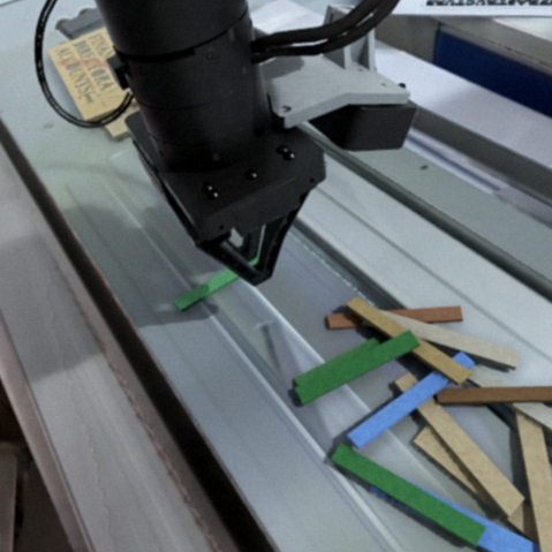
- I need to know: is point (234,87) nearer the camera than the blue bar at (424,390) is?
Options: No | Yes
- Yes
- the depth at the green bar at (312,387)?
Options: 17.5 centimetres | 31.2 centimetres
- 31.2 centimetres
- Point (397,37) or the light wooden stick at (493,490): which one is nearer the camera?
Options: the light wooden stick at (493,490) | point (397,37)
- the light wooden stick at (493,490)
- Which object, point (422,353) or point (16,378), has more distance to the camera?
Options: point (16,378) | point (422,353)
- point (16,378)
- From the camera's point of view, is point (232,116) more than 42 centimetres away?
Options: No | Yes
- No
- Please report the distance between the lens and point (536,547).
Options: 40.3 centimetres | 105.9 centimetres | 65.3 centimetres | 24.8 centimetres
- 24.8 centimetres
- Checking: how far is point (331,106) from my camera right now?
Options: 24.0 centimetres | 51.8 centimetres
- 24.0 centimetres
